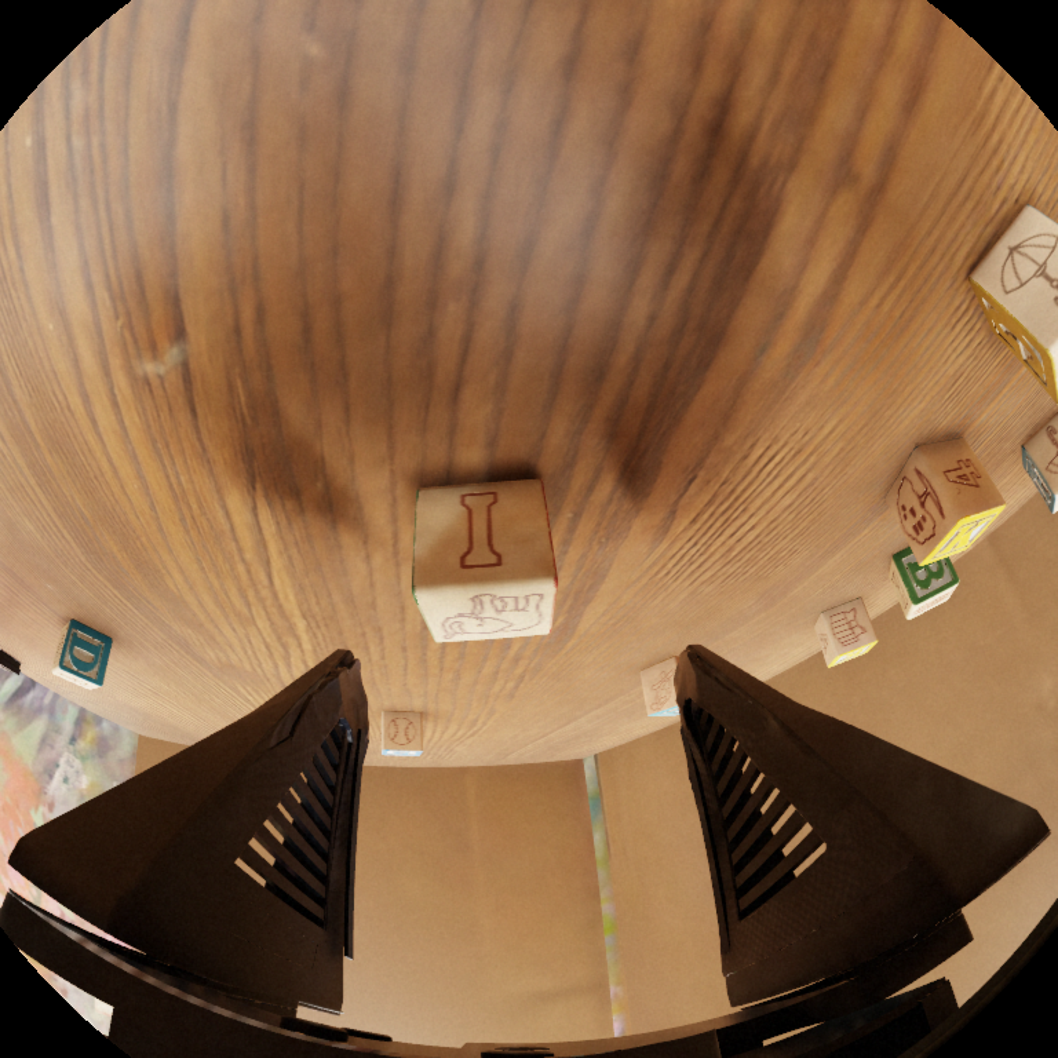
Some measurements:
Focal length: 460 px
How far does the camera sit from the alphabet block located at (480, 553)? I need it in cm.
9.7 centimetres

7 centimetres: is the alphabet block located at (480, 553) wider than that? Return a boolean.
False

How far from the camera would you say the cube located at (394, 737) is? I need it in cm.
29.1 centimetres

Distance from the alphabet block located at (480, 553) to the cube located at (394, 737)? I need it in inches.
10.1 inches

